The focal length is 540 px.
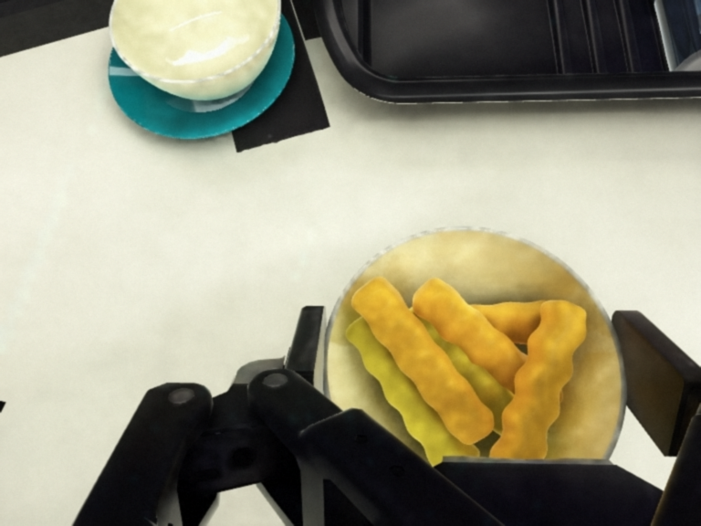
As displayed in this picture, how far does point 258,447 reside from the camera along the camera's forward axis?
11.0cm

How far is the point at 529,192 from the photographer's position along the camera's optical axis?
25.9 cm

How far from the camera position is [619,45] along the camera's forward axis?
28.2 cm

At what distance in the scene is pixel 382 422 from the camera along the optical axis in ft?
0.556

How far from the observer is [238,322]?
24.4 centimetres

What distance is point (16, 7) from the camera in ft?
4.463

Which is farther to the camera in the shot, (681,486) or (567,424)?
(567,424)

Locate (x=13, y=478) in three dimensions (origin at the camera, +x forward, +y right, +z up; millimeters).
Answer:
(225, -142, -90)

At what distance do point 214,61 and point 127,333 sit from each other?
150mm

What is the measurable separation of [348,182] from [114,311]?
12.6 cm

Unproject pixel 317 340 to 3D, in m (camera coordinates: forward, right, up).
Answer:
(0.134, -0.008, -0.019)

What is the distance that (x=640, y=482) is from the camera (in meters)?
0.089

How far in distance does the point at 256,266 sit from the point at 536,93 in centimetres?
15.2

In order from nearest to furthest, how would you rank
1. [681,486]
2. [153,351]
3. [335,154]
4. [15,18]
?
1. [681,486]
2. [153,351]
3. [335,154]
4. [15,18]

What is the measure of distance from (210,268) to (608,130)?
0.681 ft

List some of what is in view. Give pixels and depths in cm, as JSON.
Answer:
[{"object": "toy fry", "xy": [372, 308], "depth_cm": 14.9}]

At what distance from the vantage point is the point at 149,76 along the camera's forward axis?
0.244 m

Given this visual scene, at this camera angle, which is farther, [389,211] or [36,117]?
[36,117]
